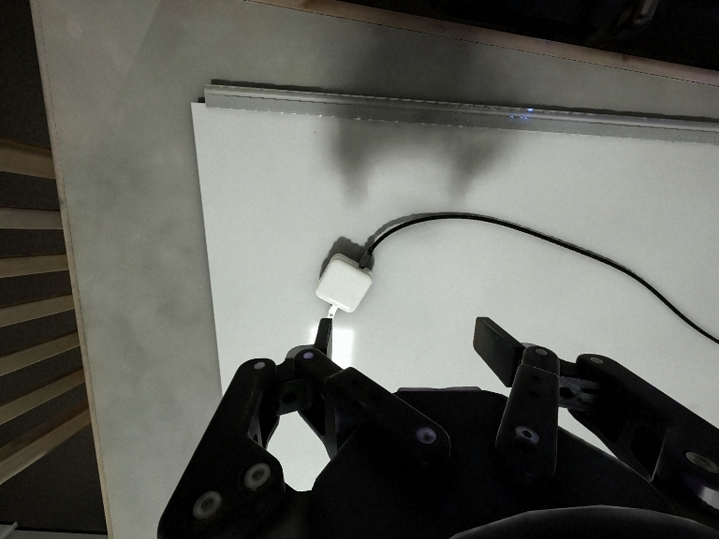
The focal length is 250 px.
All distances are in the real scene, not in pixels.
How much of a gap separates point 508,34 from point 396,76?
105mm

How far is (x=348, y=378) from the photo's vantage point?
0.084 meters

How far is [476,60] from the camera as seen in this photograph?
0.741ft

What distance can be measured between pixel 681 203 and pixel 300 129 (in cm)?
38.5

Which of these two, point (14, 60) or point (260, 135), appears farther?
point (14, 60)

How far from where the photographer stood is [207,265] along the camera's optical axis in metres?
0.266

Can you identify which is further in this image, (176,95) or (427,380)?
(427,380)

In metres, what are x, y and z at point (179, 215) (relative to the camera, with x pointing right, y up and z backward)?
(-0.182, 0.054, -0.253)

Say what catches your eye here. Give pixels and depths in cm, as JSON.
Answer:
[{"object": "black charging cable", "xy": [484, 218], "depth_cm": 24.8}, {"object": "wooden chair", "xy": [66, 425], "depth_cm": 37.1}, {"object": "white charger", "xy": [344, 285], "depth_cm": 23.8}]

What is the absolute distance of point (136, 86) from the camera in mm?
225

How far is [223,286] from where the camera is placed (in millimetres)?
264

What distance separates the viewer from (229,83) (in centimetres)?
22.6

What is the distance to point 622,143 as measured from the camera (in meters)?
0.237

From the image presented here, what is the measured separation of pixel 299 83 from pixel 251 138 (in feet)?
0.217

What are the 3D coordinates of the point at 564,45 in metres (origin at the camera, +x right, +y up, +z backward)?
(0.184, 0.202, -0.225)

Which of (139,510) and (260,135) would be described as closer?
(260,135)

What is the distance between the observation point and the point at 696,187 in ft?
0.817

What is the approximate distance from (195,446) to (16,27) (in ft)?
4.809
